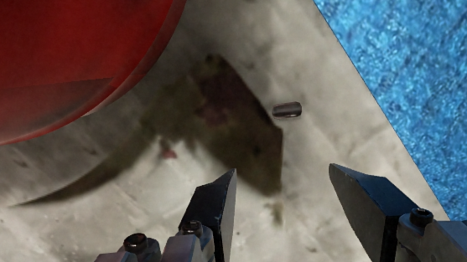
- fingertip-to-small black cylinder near (x=287, y=109) distance: 9.4 inches
- gripper tip distance to the point at (x=14, y=73): 6.3 inches
- the point at (x=17, y=39) left/right of gripper: left
- forward gap from the jaw tips along the approach axis to the point at (x=17, y=39): 1.0 inches
- gap fingertips the point at (x=29, y=98): 7.2 inches
- the point at (x=17, y=39) vertical alignment error from the gripper's centerline, hand camera: 2.5 inches up
